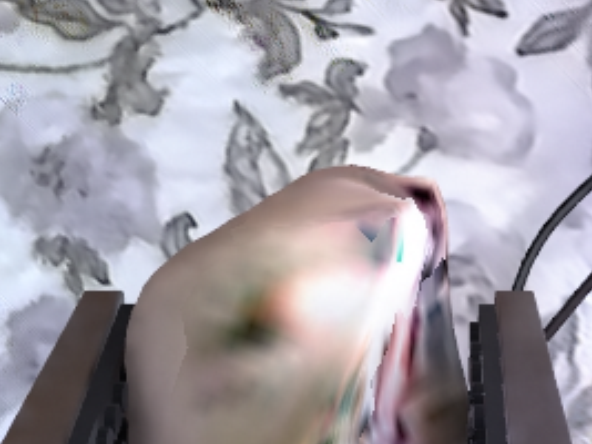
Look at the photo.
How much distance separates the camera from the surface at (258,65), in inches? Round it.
Roughly 22 in.
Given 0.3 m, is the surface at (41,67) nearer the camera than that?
No.
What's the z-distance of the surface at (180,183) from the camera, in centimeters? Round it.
Roughly 57 cm.
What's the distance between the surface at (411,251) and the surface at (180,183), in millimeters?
Roughly 439 mm.
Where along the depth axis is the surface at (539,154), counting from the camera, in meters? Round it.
Roughly 0.56 m.
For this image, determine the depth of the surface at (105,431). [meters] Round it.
Roughly 0.13 m.
